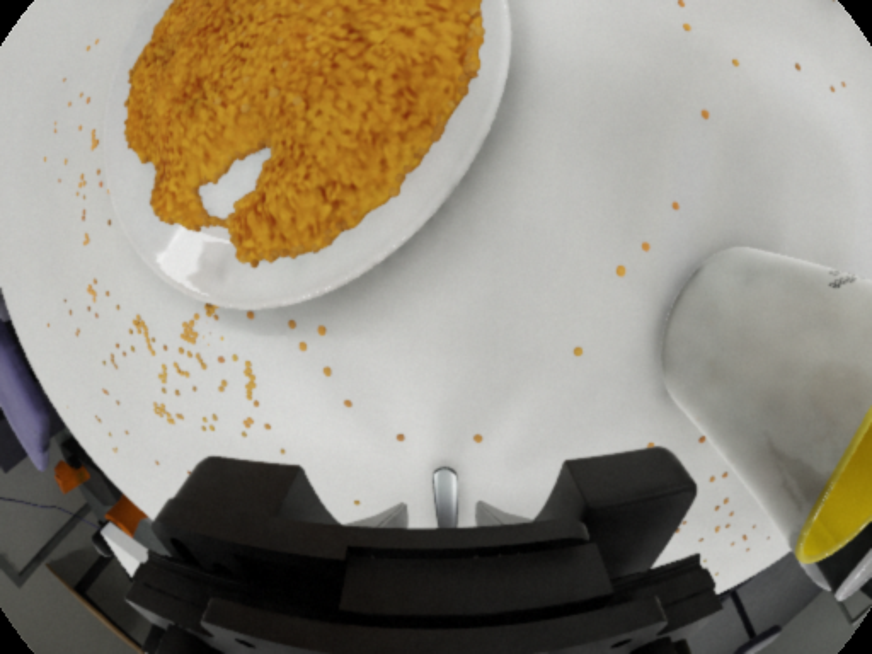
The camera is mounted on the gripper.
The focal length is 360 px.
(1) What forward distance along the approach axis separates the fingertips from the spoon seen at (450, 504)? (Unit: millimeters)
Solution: 13 millimeters
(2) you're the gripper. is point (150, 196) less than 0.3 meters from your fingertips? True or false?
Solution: true
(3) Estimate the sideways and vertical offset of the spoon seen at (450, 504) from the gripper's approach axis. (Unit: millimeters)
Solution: right: 5 millimeters, down: 13 millimeters
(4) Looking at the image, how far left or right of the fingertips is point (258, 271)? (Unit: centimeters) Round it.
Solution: left: 7 centimeters
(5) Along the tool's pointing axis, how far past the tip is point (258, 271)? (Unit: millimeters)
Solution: 17 millimeters
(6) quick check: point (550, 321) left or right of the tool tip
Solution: right
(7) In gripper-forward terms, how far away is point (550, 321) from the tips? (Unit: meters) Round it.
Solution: 0.02 meters
